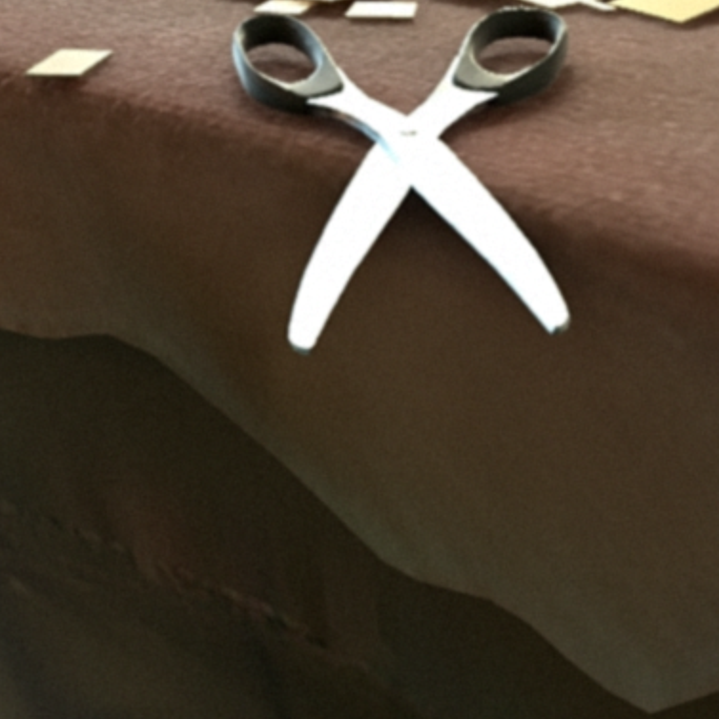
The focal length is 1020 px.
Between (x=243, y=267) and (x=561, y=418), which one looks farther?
(x=243, y=267)

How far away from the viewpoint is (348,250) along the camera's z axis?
21.2 centimetres

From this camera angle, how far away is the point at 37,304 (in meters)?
0.38

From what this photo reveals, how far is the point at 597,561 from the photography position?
0.852 feet

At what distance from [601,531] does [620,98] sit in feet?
0.41

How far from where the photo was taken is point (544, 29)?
1.056ft

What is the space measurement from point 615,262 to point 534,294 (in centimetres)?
3.5

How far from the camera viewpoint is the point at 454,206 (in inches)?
8.74

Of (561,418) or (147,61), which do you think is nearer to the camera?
(561,418)

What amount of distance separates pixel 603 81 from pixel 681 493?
0.437 ft

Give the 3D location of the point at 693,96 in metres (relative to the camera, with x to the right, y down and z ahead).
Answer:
(0.097, -0.076, 0.286)

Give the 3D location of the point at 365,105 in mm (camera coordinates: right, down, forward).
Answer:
(2, -69, 272)

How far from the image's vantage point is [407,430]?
0.28 meters

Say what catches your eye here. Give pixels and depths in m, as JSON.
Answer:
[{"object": "steel scissors", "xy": [330, 262], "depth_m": 0.209}]

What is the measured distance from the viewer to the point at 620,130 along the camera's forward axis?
266mm

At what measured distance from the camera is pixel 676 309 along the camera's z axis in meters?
0.21

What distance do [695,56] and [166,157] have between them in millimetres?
169

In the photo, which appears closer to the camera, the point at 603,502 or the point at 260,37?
the point at 603,502
